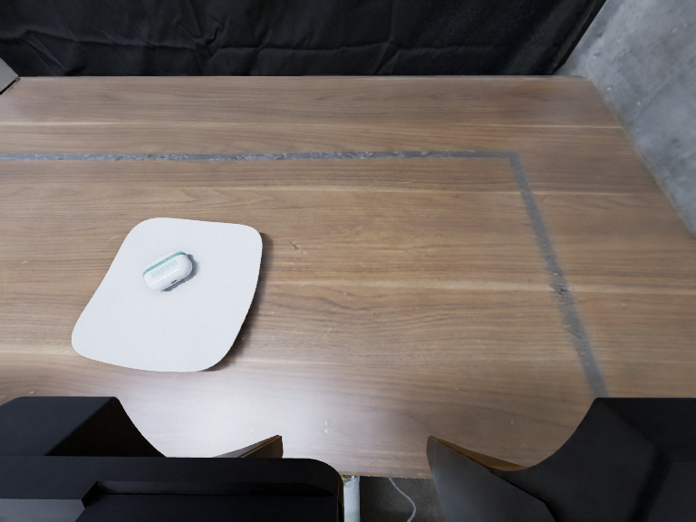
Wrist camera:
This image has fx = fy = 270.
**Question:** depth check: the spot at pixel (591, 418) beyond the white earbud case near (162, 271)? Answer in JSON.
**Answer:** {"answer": false}

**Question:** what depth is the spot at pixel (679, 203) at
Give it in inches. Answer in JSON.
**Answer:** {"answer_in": 17.4}

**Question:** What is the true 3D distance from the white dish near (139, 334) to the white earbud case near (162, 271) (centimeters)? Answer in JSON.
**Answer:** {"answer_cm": 8.5}

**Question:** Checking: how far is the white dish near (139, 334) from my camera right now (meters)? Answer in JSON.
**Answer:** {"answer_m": 0.351}

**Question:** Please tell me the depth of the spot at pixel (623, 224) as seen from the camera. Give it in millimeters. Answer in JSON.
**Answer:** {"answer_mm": 429}

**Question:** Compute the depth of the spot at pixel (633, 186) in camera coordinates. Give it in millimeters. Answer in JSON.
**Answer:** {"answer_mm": 464}

